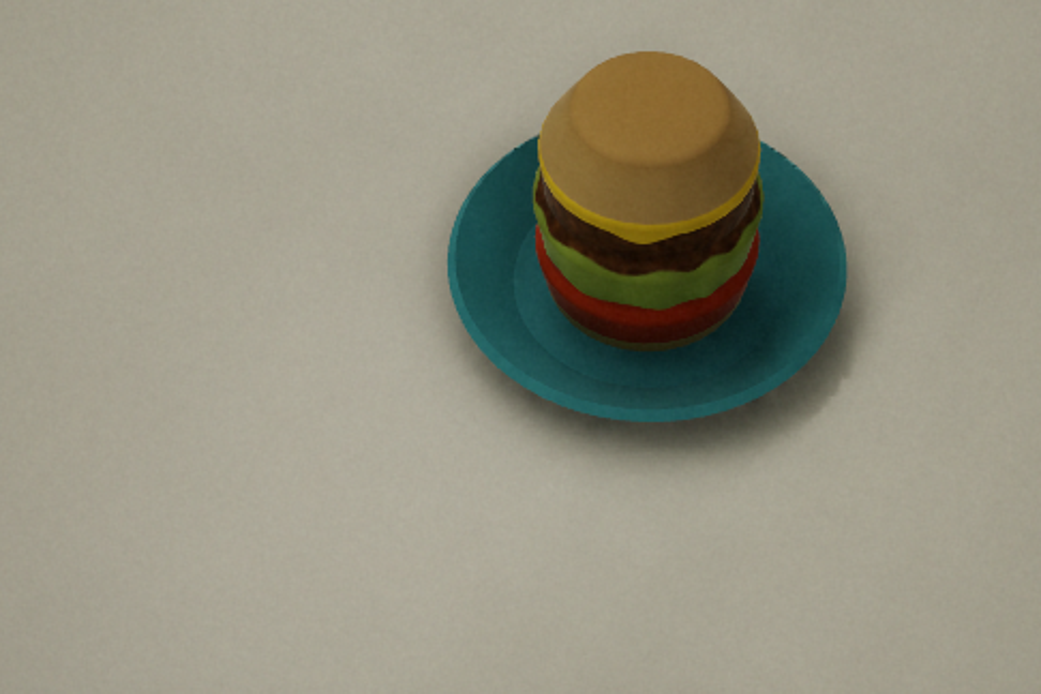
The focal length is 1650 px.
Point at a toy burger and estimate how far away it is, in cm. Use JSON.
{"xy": [660, 255], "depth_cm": 36.3}
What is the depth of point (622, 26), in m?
0.467
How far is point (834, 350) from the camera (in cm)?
39.7
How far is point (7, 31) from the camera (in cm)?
46.3
